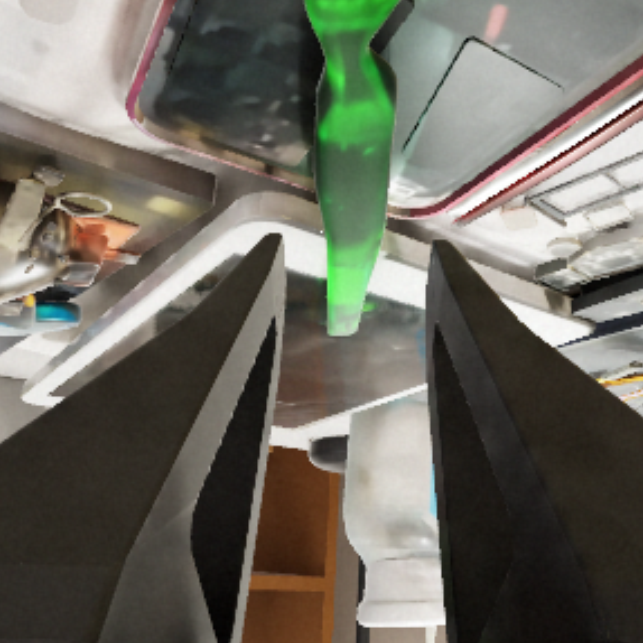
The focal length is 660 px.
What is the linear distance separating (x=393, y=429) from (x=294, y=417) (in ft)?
0.159

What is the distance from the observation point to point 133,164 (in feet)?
0.499

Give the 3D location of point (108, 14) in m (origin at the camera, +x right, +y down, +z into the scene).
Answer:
(-0.037, -0.054, 0.113)

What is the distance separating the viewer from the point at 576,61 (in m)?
0.110

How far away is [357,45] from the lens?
3.73 inches

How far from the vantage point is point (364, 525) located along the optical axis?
1.052 ft

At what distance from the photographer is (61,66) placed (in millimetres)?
126

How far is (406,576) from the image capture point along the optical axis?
31.4cm

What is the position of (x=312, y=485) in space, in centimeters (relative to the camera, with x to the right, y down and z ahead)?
(-1.1, 28.2, 122.0)

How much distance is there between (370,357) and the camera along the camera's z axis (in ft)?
0.807

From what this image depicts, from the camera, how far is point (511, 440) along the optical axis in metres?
0.065

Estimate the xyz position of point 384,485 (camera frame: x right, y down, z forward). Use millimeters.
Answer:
(31, 75, 320)

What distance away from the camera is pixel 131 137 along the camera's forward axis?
0.488 feet

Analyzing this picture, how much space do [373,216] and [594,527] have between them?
0.102 m
